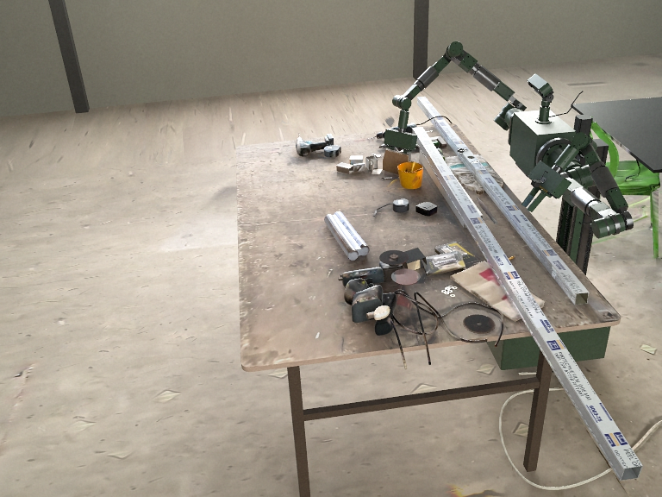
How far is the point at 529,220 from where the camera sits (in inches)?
111.12

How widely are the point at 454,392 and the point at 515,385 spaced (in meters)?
0.229

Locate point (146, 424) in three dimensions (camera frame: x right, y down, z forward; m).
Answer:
(-0.825, 0.790, 3.062)

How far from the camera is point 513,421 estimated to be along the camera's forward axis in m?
2.985

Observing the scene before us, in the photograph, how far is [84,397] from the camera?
3235mm

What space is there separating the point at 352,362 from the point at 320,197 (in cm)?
85.7

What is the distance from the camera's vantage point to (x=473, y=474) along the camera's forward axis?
2748 millimetres

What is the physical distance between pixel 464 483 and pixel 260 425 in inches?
35.82

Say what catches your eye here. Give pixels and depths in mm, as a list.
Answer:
- yellow container (410, 179): 3079 mm
- beige paper packet (477, 283): 2399 mm
- dark disc (468, 325): 2209 mm
- long aluminum profile (583, 394): 1882 mm

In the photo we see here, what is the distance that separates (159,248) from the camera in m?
4.421

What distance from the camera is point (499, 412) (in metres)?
3.038

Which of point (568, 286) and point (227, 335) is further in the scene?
point (227, 335)

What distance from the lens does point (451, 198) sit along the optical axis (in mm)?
2868

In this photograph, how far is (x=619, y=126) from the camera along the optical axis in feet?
13.076

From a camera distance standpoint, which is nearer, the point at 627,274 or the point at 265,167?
the point at 265,167

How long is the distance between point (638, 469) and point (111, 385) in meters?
2.430

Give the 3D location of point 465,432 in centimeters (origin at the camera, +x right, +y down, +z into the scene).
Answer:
(58.1, 79.2, 294.1)

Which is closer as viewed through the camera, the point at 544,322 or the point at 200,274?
the point at 544,322
